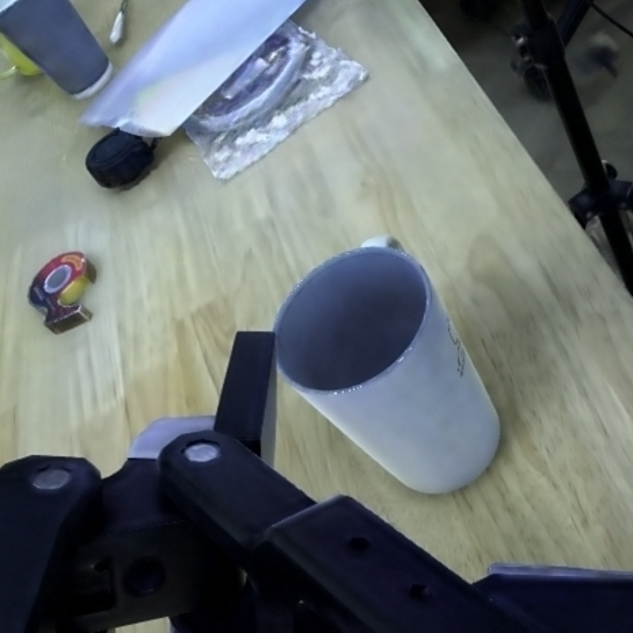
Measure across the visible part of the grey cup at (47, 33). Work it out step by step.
Actual size ≈ 7.4 cm
Edges: (25, 56), (74, 8)
Size in pixels = √((74 − 25)² + (56 − 8)²) = 69 px
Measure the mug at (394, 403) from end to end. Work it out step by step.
Actual size ≈ 14.1 cm
Edges: (321, 263), (441, 493)
Size in pixels = √((441 − 321)² + (493 − 263)²) = 259 px
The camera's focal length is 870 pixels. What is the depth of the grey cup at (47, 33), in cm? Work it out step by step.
Depth = focal length × actual size / size in pixels = 870 × 7.4 / 69 = 93.3 cm
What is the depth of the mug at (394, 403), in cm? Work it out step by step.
Depth = focal length × actual size / size in pixels = 870 × 14.1 / 259 = 47.4 cm
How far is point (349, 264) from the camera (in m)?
0.442
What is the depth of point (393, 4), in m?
0.790
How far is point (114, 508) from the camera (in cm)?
11.1
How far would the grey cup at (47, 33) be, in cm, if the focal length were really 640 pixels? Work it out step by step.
Depth = focal length × actual size / size in pixels = 640 × 7.4 / 69 = 68.6 cm
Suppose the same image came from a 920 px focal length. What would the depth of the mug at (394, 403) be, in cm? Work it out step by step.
Depth = focal length × actual size / size in pixels = 920 × 14.1 / 259 = 50.1 cm
